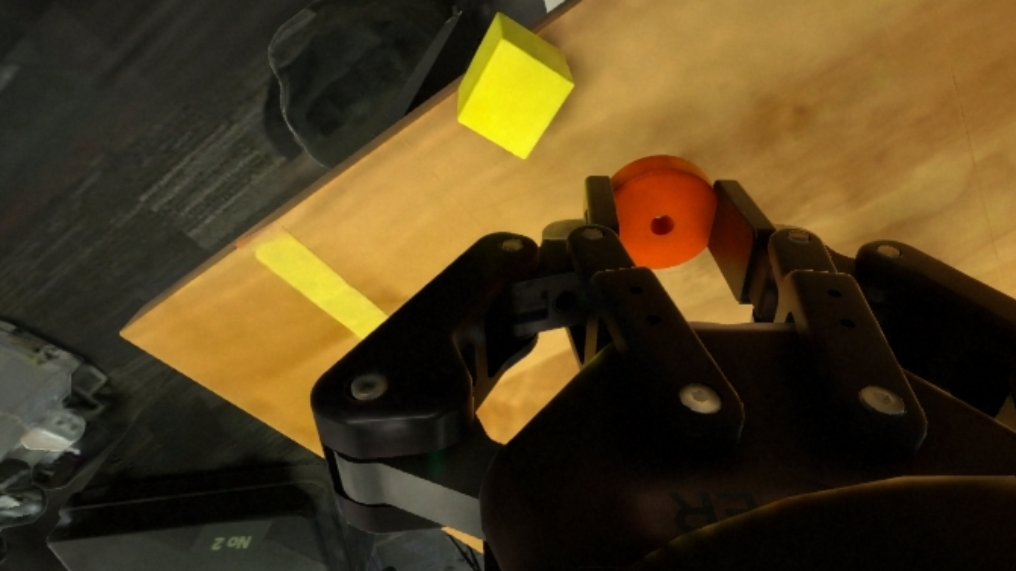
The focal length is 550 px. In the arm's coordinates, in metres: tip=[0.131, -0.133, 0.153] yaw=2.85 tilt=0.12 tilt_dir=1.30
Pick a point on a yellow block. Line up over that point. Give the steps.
Yellow block: at (527, 81)
Going straight down, the gripper lands at: (632, 117)
Error right in the picture ≈ -0.042 m
Error up in the picture ≈ 0.024 m
Picture right, in the arm's axes = (cos(yaw), sin(yaw)) = (cos(2.85), sin(2.85)) = (-0.958, 0.287)
Picture up, in the arm's axes = (-sin(yaw), cos(yaw)) = (-0.287, -0.958)
Move = error right · picture right + error up · picture up = -0.042 · (-0.958, 0.287) + 0.024 · (-0.287, -0.958) = (0.033, -0.035) m
New position = tip + move = (0.131, -0.133) + (0.033, -0.035) = (0.164, -0.168) m
Length of the move = √(0.033² + (-0.035)²) = 0.048 m
Already lined up (within 0.02 m)? 0.048 ≥ 0.02, so no
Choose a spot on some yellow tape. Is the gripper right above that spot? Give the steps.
Yellow tape: at (294, 264)
Going straight down, the gripper lands at: (632, 117)
Error right in the picture ≈ -0.158 m
Error up in the picture ≈ -0.080 m
Picture right, in the arm's axes = (cos(yaw), sin(yaw)) = (cos(2.85), sin(2.85)) = (-0.958, 0.287)
Picture up, in the arm's axes = (-sin(yaw), cos(yaw)) = (-0.287, -0.958)
Move = error right · picture right + error up · picture up = -0.158 · (-0.958, 0.287) + (-0.080) · (-0.287, -0.958) = (0.174, 0.031) m
New position = tip + move = (0.131, -0.133) + (0.174, 0.031) = (0.305, -0.102) m
Length of the move = √(0.174² + 0.031²) = 0.177 m
Lined up (within 0.02 m)? 0.177 ≥ 0.02, so no
